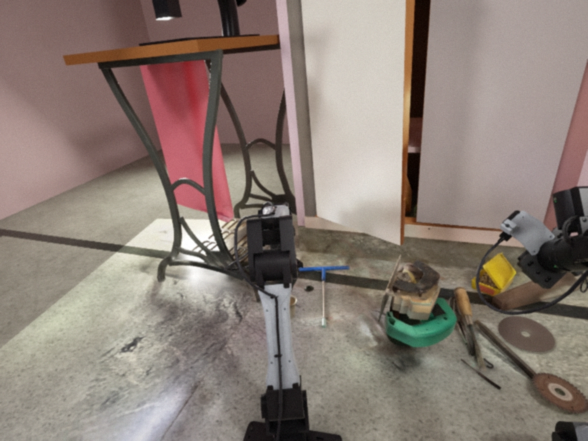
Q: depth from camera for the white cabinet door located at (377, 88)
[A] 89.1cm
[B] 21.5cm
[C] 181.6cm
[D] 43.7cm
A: [A] 89.1cm
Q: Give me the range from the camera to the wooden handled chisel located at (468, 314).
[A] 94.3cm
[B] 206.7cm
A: [A] 94.3cm
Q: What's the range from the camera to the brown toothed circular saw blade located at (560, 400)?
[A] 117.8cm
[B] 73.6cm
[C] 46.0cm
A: [B] 73.6cm
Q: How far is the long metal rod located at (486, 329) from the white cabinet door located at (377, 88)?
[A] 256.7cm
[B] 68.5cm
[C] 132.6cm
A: [B] 68.5cm
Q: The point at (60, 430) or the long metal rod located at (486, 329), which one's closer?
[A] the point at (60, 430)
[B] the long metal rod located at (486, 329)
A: [A] the point at (60, 430)
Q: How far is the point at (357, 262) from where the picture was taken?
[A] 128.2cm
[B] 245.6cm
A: [A] 128.2cm
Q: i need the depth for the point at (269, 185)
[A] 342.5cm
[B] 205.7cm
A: [B] 205.7cm
